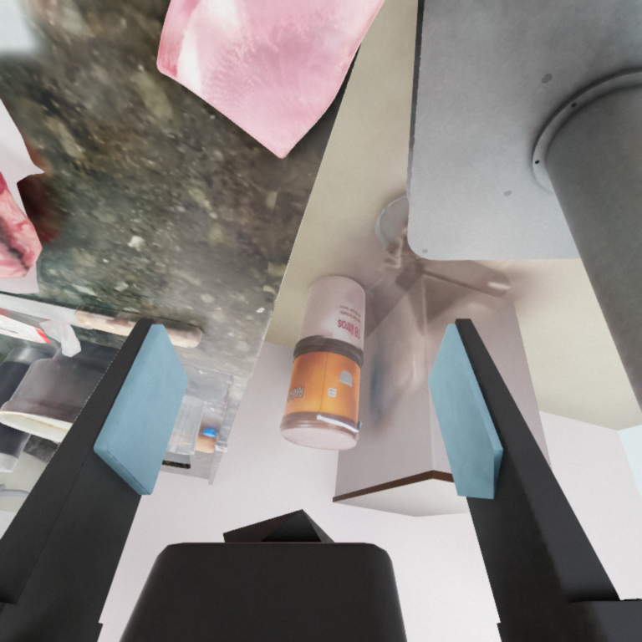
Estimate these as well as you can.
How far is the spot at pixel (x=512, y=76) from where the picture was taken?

~49.4 cm

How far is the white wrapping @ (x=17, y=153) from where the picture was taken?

~22.3 cm

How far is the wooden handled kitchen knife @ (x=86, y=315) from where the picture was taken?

~38.8 cm

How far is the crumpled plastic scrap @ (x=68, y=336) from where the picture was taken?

~42.8 cm

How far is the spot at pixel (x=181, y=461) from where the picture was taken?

~147.9 cm

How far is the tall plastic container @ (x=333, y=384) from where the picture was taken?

~124.9 cm

